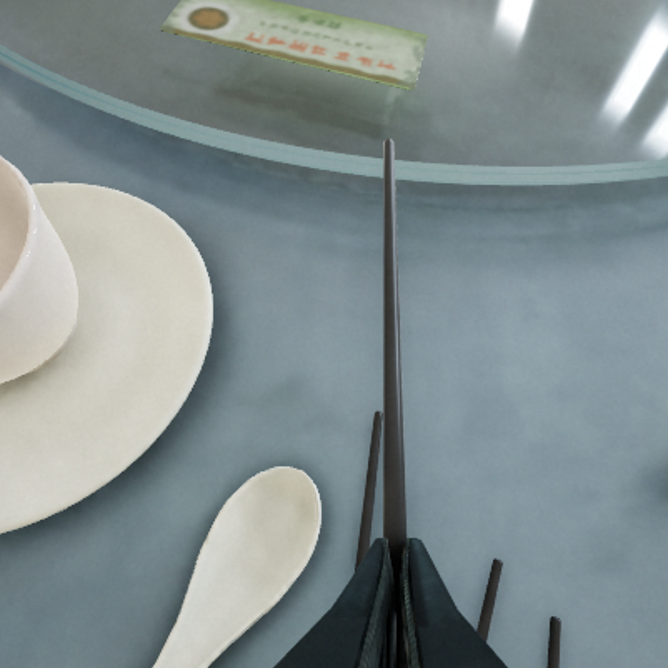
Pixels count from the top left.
Prompt: Estimate the distance from the camera to the white spoon @ (280, 510). Report lengths in centimetres. Return JSON.
Response: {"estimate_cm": 14.0}

Prompt: Estimate the distance from the camera to point (368, 503). Report lengths in centimetres. Return JSON.
Response: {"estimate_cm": 13.5}

Prompt: Estimate the distance from the camera to point (7, 422). Report lengths in centimetres. Return JSON.
Response: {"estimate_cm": 18.2}

Prompt: Estimate the distance from the camera to point (14, 260). Report lengths in centimetres. Return JSON.
Response: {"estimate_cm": 21.2}

